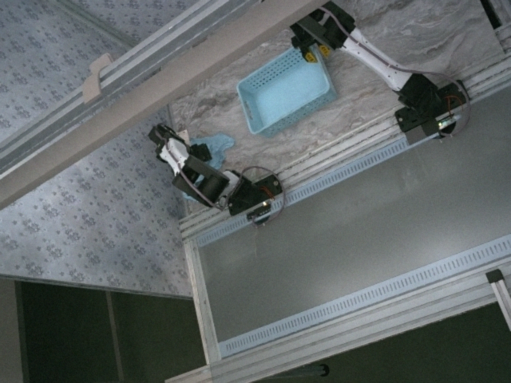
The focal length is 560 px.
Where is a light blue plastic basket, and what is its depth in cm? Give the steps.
Position in the image: (282, 92)
Opposite edges: (244, 114), (325, 66)
Span in the image = √((325 - 244)² + (114 - 66)²) = 94 px
Real span ≈ 30.4 cm
Depth = focal length × real span / span in the image = 560 × 30.4 / 94 = 181.1 cm
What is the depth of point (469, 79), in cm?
153.7
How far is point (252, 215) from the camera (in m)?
1.823
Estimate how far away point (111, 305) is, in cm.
291.1
